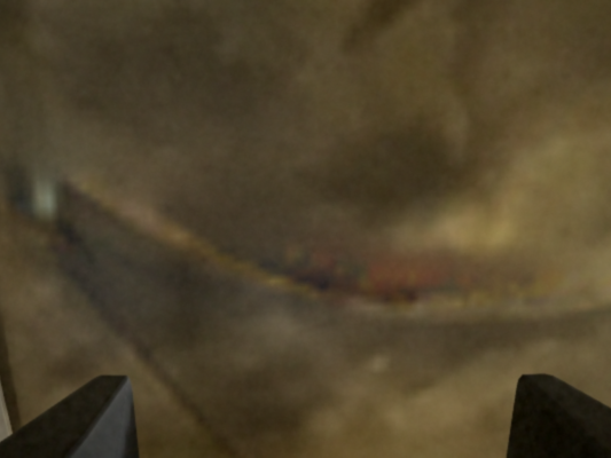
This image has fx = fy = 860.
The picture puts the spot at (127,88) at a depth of sixteen centimetres.
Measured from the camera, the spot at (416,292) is eighteen centimetres away.
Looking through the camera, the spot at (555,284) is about nineteen centimetres away.
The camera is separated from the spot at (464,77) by seventeen centimetres.
